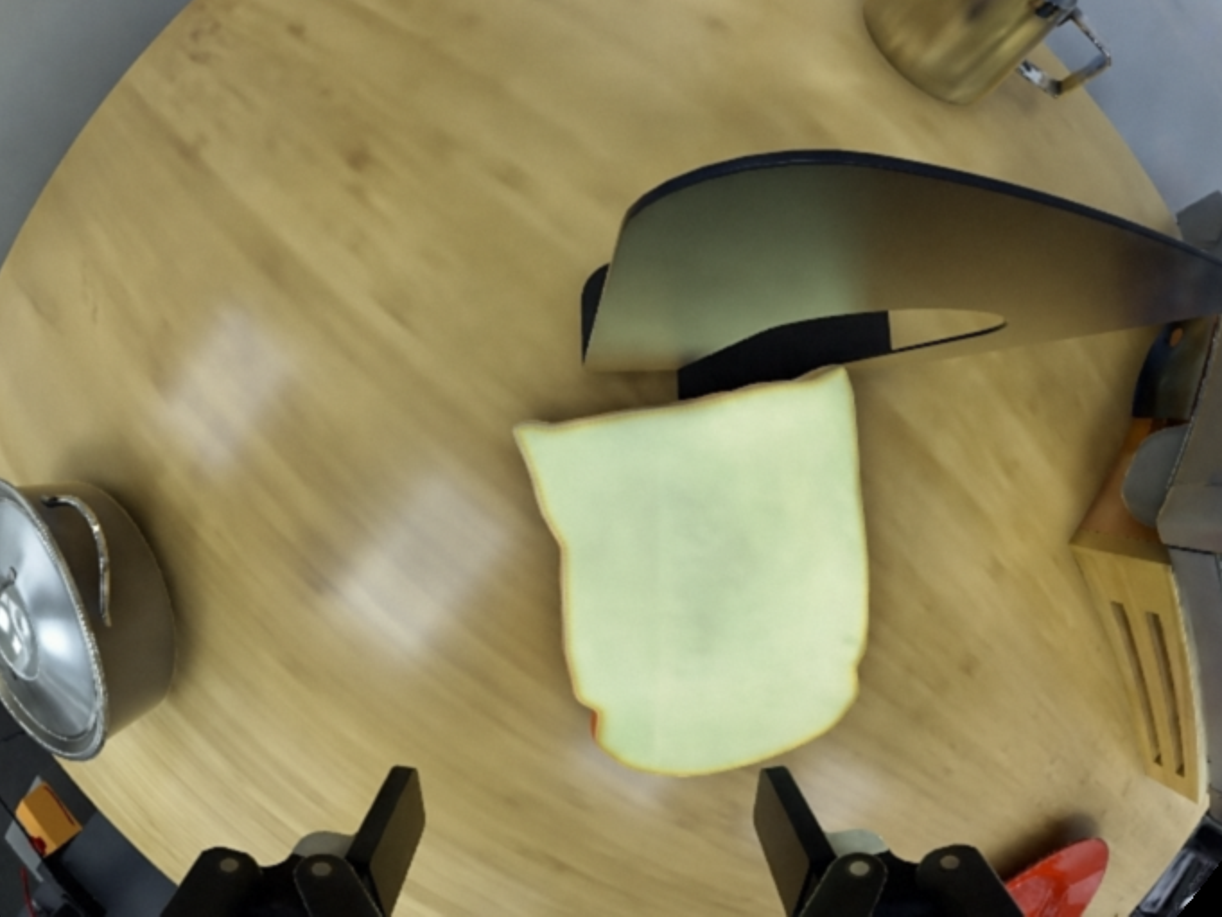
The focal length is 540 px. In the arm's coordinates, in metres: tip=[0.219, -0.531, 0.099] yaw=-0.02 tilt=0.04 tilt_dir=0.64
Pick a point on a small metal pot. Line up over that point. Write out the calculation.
Small metal pot: pixel (78, 528)
Going straight down, the gripper lands at: (585, 689)
Offset right in the picture ≈ -0.193 m
Offset up in the picture ≈ 0.053 m
Picture right, in the arm's axes = (cos(yaw), sin(yaw)) = (cos(-0.02), sin(-0.02)) = (1.000, -0.020)
Picture up, in the arm's axes = (-sin(yaw), cos(yaw)) = (0.020, 1.000)
Move = offset right · picture right + offset up · picture up = -0.193 · (1.000, -0.020) + 0.053 · (0.020, 1.000) = (-0.192, 0.057) m
New position = tip + move = (0.219, -0.531) + (-0.192, 0.057) = (0.027, -0.474) m
Length of the move = √((-0.192)² + 0.057²) = 0.200 m
Lined up before the move (within 0.02 m)? 0.200 ≥ 0.02, so no
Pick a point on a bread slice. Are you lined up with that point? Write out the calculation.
Bread slice: pixel (758, 532)
Going straight down, the gripper lands at: (585, 689)
Offset right in the picture ≈ 0.052 m
Offset up in the picture ≈ 0.063 m
Picture right, in the arm's axes = (cos(yaw), sin(yaw)) = (cos(-0.02), sin(-0.02)) = (1.000, -0.020)
Picture up, in the arm's axes = (-sin(yaw), cos(yaw)) = (0.020, 1.000)
Move = offset right · picture right + offset up · picture up = 0.052 · (1.000, -0.020) + 0.063 · (0.020, 1.000) = (0.053, 0.062) m
New position = tip + move = (0.219, -0.531) + (0.053, 0.062) = (0.272, -0.469) m
Length of the move = √(0.053² + 0.062²) = 0.082 m
Lined up (within 0.02 m)? 0.082 ≥ 0.02, so no
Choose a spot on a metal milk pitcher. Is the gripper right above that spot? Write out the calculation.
Metal milk pitcher: pixel (980, 22)
Going straight down, the gripper lands at: (585, 689)
Offset right in the picture ≈ 0.157 m
Offset up in the picture ≈ 0.254 m
Picture right, in the arm's axes = (cos(yaw), sin(yaw)) = (cos(-0.02), sin(-0.02)) = (1.000, -0.020)
Picture up, in the arm's axes = (-sin(yaw), cos(yaw)) = (0.020, 1.000)
Move = offset right · picture right + offset up · picture up = 0.157 · (1.000, -0.020) + 0.254 · (0.020, 1.000) = (0.162, 0.251) m
New position = tip + move = (0.219, -0.531) + (0.162, 0.251) = (0.381, -0.280) m
Length of the move = √(0.162² + 0.251²) = 0.299 m
Lined up (within 0.02 m)? 0.299 ≥ 0.02, so no
